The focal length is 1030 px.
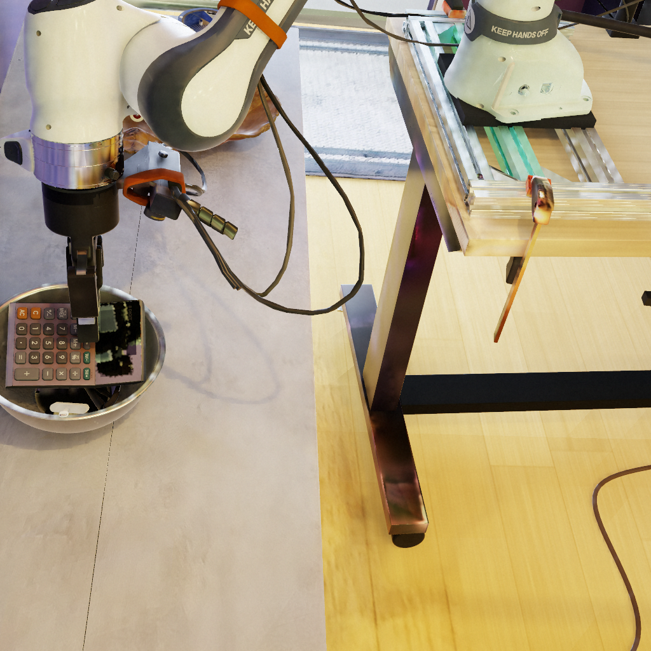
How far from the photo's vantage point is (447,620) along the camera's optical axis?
1.861m

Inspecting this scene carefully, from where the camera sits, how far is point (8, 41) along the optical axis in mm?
1727

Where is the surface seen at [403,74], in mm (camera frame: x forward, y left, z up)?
(1691, -128, 413)

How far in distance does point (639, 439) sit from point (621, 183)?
0.932m

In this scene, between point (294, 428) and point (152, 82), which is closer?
point (152, 82)

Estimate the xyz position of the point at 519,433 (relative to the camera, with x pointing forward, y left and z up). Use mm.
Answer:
(2186, -411, -230)

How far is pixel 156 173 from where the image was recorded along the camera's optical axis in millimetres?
1008

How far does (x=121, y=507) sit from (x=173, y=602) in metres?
0.119

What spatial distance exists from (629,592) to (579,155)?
89.5 cm

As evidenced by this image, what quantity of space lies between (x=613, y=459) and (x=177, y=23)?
1.519 metres

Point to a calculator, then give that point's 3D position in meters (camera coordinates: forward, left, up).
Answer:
(119, 358), at (1.097, 0.219, -0.036)

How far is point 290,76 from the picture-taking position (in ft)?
5.375

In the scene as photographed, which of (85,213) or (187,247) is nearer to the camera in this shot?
(85,213)

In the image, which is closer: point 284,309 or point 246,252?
point 284,309

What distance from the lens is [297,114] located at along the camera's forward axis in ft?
5.143

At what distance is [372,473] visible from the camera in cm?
206.3

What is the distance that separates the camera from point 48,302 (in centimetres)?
111.6

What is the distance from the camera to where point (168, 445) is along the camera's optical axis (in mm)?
1100
